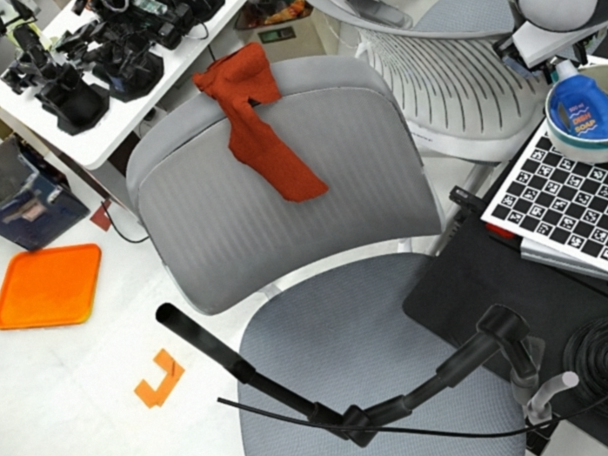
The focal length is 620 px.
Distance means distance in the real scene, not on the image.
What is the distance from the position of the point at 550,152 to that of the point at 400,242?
0.415m

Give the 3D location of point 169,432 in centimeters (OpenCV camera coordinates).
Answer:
(-39.4, 59.6, 179.2)

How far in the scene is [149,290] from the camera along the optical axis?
2066 mm

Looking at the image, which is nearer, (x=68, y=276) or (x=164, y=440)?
(x=164, y=440)

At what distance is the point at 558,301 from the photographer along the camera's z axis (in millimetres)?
850

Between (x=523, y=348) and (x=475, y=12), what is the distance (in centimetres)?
114.9

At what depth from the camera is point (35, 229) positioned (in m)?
2.272

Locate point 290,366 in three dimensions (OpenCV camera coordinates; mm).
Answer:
(-25, 260, 1169)

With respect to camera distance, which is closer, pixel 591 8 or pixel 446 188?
pixel 591 8

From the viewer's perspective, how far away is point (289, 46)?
7.008 ft

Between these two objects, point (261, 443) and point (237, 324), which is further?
point (237, 324)

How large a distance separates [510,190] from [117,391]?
146.1cm

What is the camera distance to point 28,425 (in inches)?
77.24

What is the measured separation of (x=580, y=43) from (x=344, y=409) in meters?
0.676

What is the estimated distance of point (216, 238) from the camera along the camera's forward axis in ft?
3.458

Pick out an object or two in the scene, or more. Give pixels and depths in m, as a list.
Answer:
- rust-red towel [246,145]: 0.952 m
- storage bin [33,200]: 2.212 m
- orange tray [34,289]: 2.211 m

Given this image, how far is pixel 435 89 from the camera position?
1.261 meters

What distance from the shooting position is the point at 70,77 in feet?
4.932
